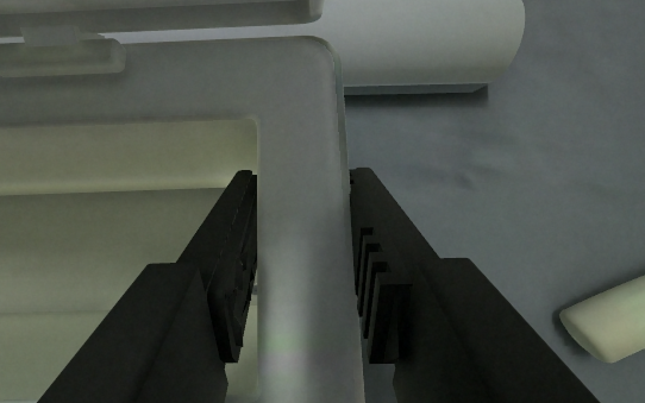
distance camera the spot at (195, 58)
In metres, please. Digits only.
Answer: 0.057
Please verify whether the lens is less than 0.09 meters from the spot at (168, 196). (yes/no)
Answer: no
What distance separates the spot at (13, 258) from the camera, in metres? Digits only.
Answer: 0.112
Please identify which of the spot at (412, 218) and the spot at (221, 58) is nearest the camera.
Answer: spot at (221, 58)
Tell me how far into the scene the spot at (515, 206) sits, measured from the camera. In metres, please. Digits only.
Answer: 0.149
Camera-to-spot at (587, 207) range, in metres? Digits only.
Answer: 0.152
